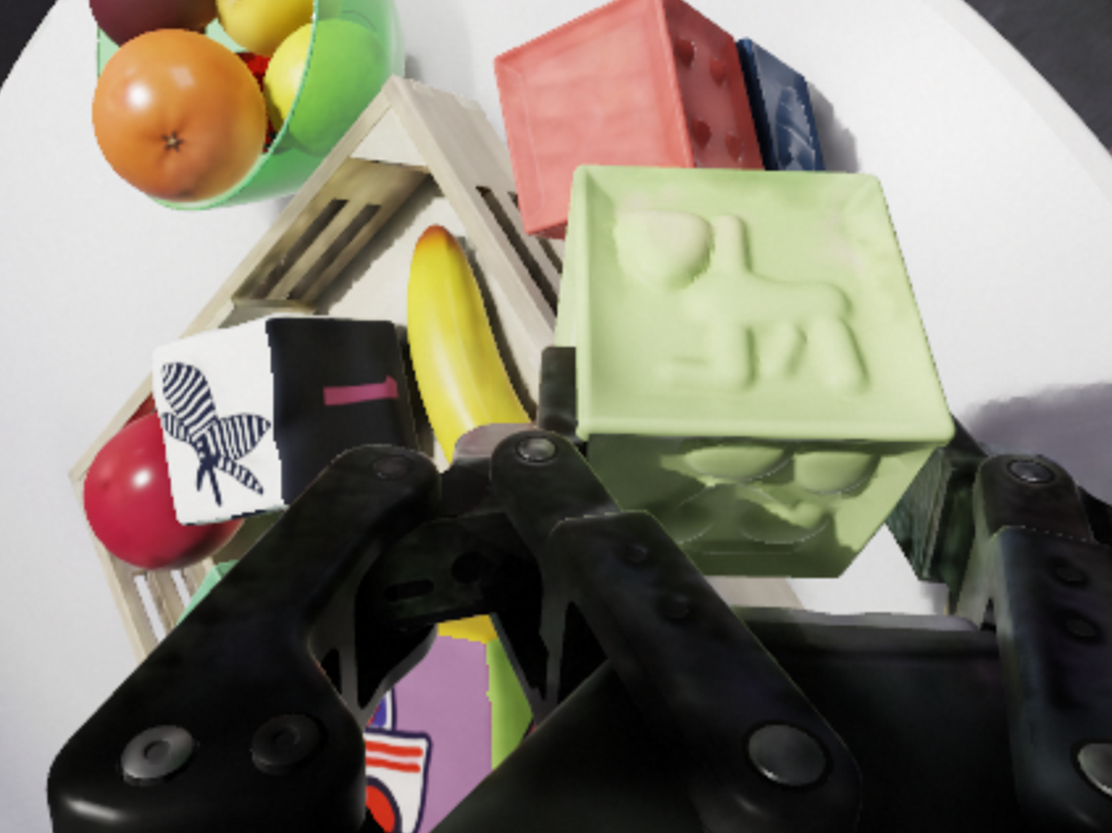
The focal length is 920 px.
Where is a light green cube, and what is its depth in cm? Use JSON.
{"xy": [784, 314], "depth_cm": 14.2}
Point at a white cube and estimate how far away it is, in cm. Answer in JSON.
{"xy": [258, 416], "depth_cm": 35.7}
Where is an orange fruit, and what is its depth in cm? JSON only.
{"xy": [153, 106], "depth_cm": 35.8}
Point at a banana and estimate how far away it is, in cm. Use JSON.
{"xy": [445, 335], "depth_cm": 36.7}
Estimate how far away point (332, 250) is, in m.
0.436
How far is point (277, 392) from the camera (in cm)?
35.4
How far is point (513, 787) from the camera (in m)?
0.074
